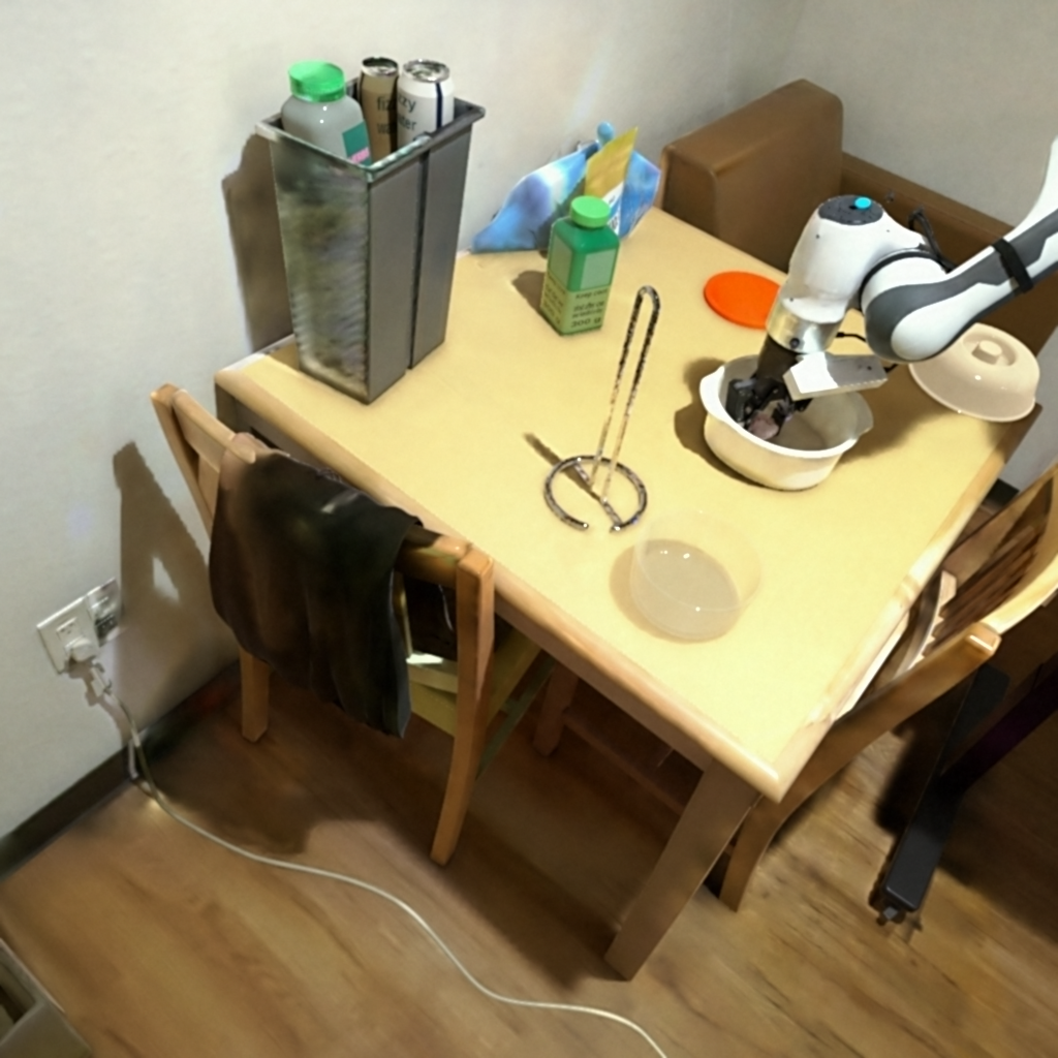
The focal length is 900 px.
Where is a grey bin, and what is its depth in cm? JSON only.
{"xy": [383, 324], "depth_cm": 115.4}
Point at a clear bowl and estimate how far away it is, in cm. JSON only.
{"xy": [702, 564], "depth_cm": 111.0}
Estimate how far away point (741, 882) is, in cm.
154.7
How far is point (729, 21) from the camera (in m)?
1.85
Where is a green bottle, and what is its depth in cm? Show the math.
Position in the image: (577, 278)
Opposite edges: (569, 334), (587, 227)
Span in the image = √((587 − 569)² + (334 − 227)²) = 109 px
Actual span ≈ 16.8 cm
Depth = focal length × actual span ÷ span in the image = 900 × 16.8 ÷ 109 = 138.7 cm
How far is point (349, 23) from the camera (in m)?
1.10
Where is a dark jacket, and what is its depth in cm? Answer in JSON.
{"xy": [313, 576], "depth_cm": 100.3}
